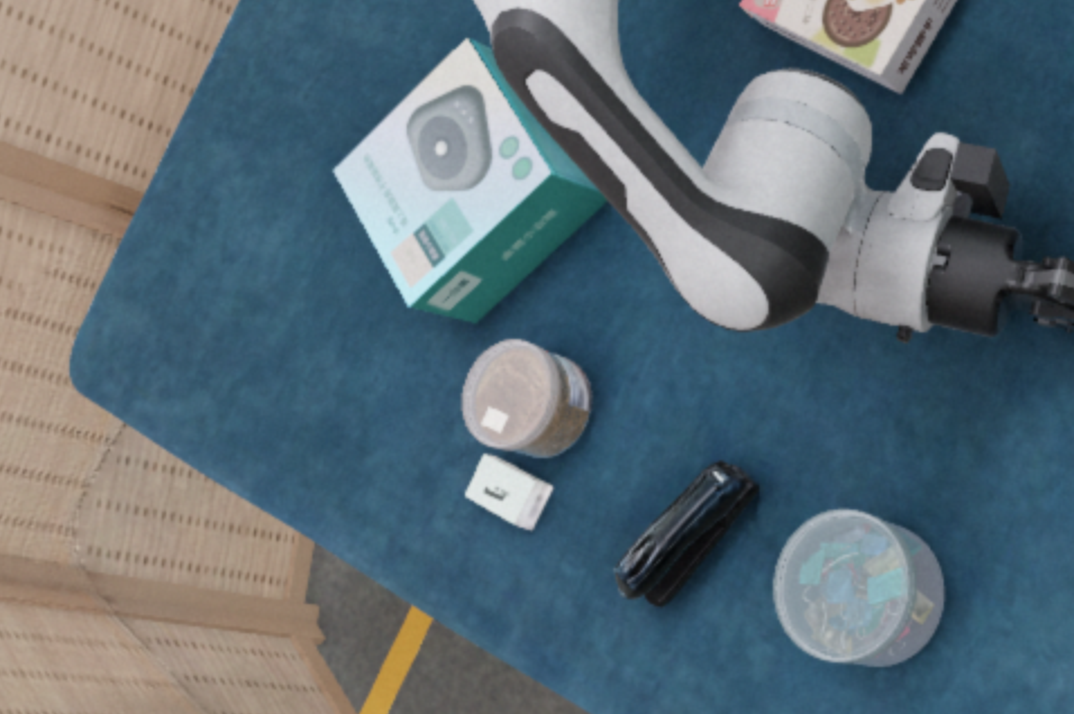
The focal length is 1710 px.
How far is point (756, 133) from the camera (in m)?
1.069
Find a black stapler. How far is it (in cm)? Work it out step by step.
Location: (666, 573)
Edge pixels: (629, 599), (742, 469)
Apparent size = √((742 − 629)² + (599 − 469)²) = 172 px
True size ≈ 12.5 cm
Distance from the camera = focal length × true size / apparent size = 1710 × 12.5 / 172 = 124.3 cm
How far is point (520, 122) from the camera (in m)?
1.381
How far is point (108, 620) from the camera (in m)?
2.034
